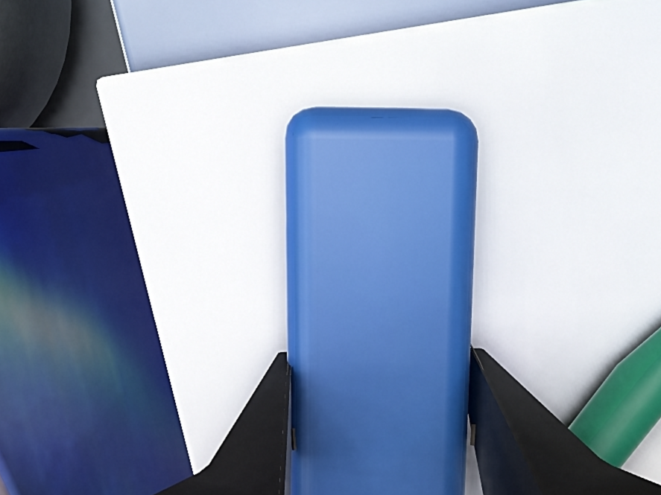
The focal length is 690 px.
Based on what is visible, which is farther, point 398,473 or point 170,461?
point 170,461

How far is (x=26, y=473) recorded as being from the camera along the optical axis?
177 millimetres

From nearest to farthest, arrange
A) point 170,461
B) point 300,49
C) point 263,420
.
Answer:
point 263,420 < point 300,49 < point 170,461

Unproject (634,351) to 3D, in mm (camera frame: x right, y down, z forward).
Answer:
(45, 16, 104)

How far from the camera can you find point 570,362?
0.11 metres

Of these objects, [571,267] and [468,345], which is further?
[571,267]

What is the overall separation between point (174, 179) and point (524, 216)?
0.05 metres

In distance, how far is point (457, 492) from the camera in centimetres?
8.7

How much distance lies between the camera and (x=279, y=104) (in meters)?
0.10

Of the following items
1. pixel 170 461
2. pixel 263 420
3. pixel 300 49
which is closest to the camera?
pixel 263 420

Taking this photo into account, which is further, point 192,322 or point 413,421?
point 192,322

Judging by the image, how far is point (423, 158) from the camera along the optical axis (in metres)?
0.08

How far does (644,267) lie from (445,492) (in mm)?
47

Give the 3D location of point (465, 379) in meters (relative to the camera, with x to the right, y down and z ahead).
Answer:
(0.016, 0.016, 0.085)

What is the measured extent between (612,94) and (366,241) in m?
0.05

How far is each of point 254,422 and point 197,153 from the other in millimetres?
45

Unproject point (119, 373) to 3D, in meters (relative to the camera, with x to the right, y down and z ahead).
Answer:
(-0.081, 0.048, 0.262)

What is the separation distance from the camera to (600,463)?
64 mm

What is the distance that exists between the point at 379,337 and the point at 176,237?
0.04 metres

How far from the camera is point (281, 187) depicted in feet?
0.34

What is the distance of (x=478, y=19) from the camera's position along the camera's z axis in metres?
0.10

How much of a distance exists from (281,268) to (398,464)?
3.4 cm

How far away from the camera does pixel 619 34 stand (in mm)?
100
